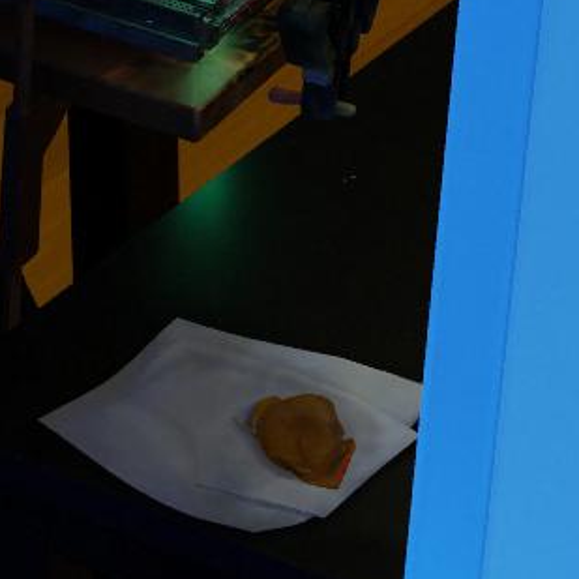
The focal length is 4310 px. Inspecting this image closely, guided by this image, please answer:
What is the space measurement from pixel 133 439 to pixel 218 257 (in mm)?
236

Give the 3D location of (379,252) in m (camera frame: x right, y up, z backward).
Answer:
(0.059, 0.025, -2.848)

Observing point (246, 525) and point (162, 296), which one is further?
point (162, 296)

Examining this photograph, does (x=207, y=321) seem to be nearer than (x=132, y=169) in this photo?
Yes

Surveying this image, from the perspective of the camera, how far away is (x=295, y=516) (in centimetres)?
257.1

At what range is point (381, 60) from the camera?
307.6 centimetres

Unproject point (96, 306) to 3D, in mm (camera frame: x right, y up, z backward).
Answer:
(-124, -11, -2767)

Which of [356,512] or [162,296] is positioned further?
[162,296]

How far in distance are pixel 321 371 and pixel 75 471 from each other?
0.610 feet

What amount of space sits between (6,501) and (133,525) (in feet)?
0.406

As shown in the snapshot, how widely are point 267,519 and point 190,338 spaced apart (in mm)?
215

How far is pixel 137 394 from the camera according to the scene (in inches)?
105.40

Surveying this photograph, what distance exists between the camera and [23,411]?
2.657 metres

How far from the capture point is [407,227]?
2877 millimetres

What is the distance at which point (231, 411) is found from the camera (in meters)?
2.665

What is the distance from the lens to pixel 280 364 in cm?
271.4

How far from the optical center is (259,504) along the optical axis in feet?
8.468
